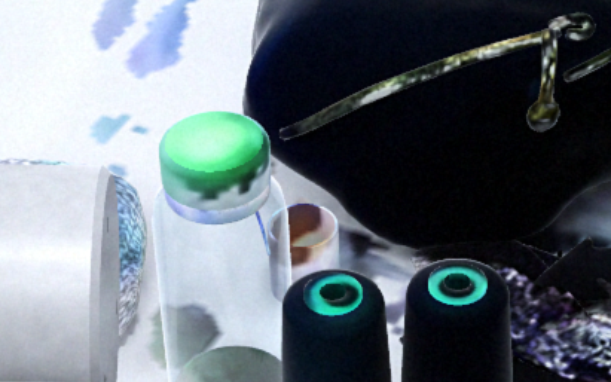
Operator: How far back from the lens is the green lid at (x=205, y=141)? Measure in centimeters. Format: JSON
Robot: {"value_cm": 104}
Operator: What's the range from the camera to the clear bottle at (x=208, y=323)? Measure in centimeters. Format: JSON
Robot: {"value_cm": 107}
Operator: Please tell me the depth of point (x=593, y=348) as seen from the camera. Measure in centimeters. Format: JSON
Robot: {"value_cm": 114}
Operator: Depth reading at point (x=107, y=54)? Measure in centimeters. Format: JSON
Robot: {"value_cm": 138}
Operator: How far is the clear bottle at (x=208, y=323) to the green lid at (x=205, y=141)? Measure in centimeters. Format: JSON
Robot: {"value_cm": 9}
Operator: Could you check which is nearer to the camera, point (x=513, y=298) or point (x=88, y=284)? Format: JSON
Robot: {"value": "point (x=88, y=284)"}
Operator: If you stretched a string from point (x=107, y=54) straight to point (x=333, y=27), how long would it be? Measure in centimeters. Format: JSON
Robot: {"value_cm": 25}
